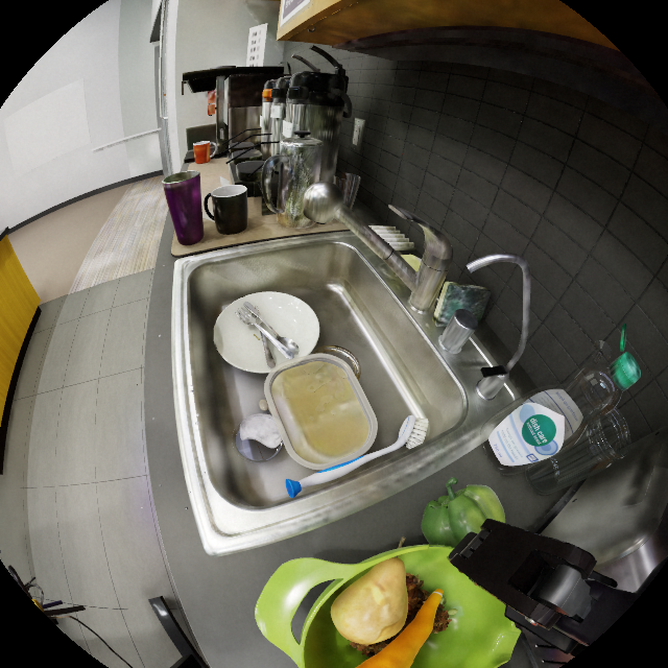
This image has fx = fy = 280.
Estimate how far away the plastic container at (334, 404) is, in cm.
45.6
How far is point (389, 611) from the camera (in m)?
0.14
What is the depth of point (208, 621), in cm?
15.3
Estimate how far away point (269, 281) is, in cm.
62.6
